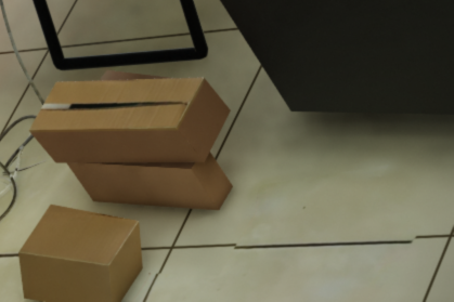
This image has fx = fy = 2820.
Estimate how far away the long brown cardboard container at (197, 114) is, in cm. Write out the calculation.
True size ≈ 10.3 cm
Edge pixels: (129, 80), (130, 162)
Size in pixels = sqrt((130 - 129)^2 + (162 - 80)^2) = 82 px
Depth = focal length * true size / size in pixels = 2820 * 10.3 / 82 = 354.2 cm
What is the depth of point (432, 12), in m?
3.183
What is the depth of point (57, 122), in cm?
354.8
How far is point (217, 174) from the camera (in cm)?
347.4
